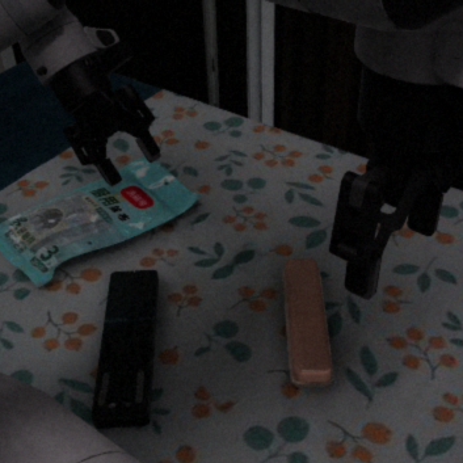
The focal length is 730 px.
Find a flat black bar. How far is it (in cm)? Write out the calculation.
Pixel: (138, 324)
Endpoints: (101, 347), (154, 351)
Span in the image = √((154 - 101)² + (351 - 347)²) = 53 px
Real span ≈ 6.3 cm
Distance = focal length · real span / span in the image = 730 · 6.3 / 53 = 86.8 cm
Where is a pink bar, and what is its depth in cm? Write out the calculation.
Pixel: (306, 294)
Endpoints: (288, 321), (325, 318)
Span in the image = √((325 - 288)² + (321 - 318)²) = 37 px
Real span ≈ 4.3 cm
Distance = focal length · real span / span in the image = 730 · 4.3 / 37 = 84.8 cm
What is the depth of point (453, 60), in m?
0.393
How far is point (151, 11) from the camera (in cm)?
188.0
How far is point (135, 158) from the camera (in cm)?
119.1
